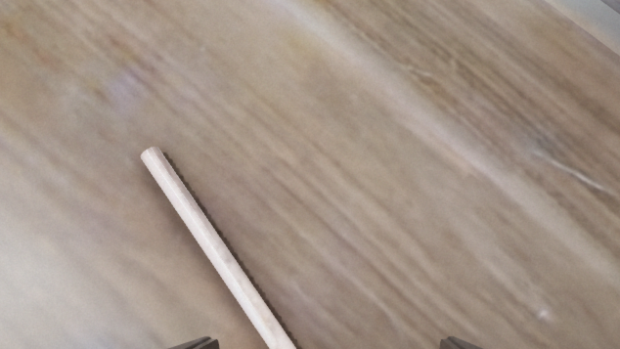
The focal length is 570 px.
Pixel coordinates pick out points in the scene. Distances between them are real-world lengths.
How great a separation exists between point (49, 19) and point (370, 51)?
0.371ft

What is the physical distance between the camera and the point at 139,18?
0.670ft

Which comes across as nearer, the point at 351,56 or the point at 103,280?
the point at 103,280

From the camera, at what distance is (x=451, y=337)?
0.328 feet

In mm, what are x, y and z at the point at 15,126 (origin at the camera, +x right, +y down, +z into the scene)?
(-95, -16, 191)

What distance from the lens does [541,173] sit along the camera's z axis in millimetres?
193

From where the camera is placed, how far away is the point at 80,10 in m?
0.204

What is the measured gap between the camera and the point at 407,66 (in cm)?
20.3

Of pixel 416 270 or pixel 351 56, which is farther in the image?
pixel 351 56

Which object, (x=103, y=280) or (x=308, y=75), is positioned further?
(x=308, y=75)

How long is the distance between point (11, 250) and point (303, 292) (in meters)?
0.089

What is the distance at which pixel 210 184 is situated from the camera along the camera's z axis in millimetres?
188

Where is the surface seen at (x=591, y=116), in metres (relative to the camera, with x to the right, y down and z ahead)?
(0.103, -0.021, 0.200)

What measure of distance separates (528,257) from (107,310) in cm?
13.3

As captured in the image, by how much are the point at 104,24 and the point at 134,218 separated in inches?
2.80

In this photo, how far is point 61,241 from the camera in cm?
18.1

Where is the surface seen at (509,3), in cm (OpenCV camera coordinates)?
(7.8, -6.7, 21.2)

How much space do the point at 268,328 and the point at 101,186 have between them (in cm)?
7.0

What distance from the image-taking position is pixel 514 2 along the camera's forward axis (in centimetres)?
21.3

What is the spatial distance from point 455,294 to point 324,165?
0.059 m

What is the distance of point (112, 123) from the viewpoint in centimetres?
19.3
